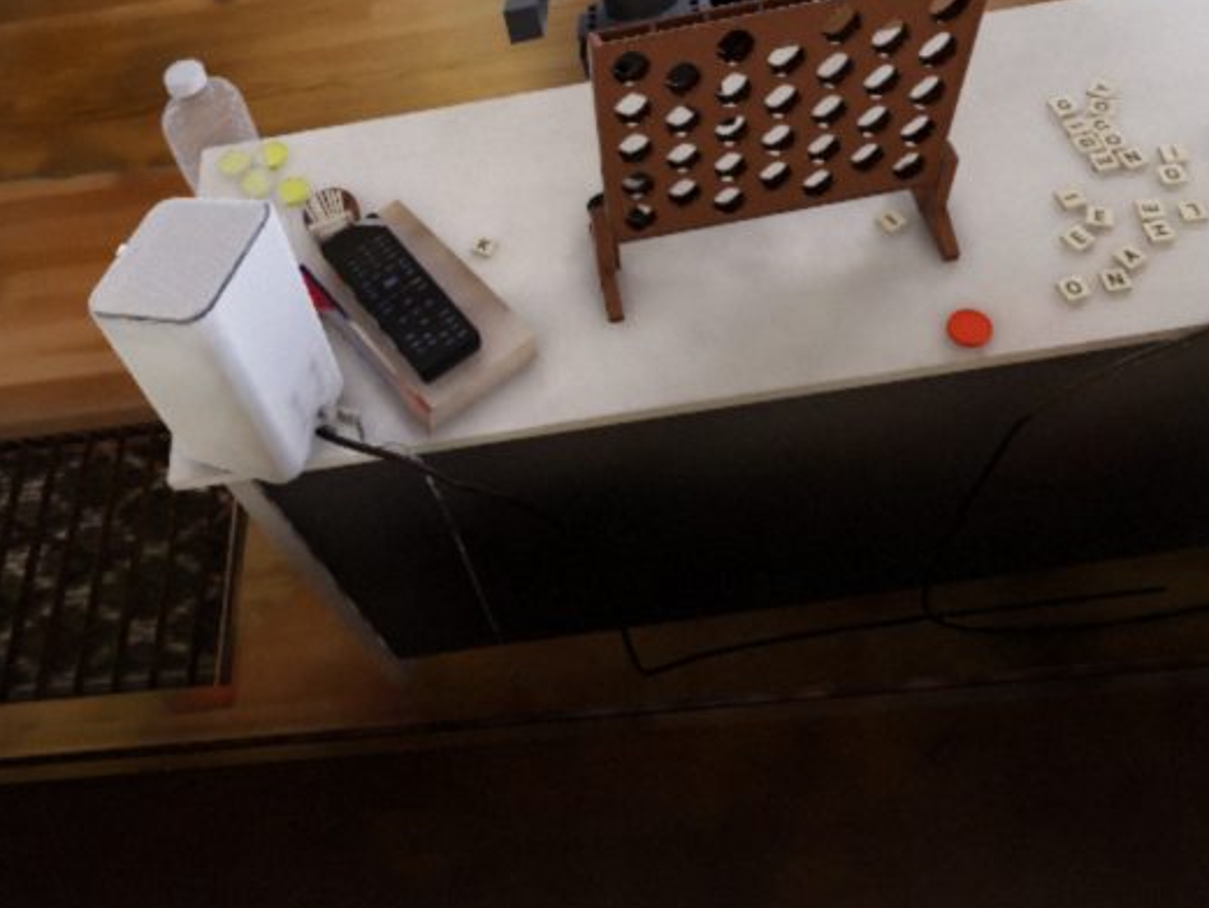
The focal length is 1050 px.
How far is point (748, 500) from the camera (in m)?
0.94
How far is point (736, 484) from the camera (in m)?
0.92
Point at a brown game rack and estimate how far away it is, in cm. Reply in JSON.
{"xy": [880, 177], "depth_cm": 78.8}
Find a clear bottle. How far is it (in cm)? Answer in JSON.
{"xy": [200, 119], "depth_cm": 77.8}
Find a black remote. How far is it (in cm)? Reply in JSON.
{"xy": [365, 258], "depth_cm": 83.2}
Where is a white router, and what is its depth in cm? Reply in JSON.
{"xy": [219, 314], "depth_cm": 62.5}
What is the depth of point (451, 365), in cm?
77.7
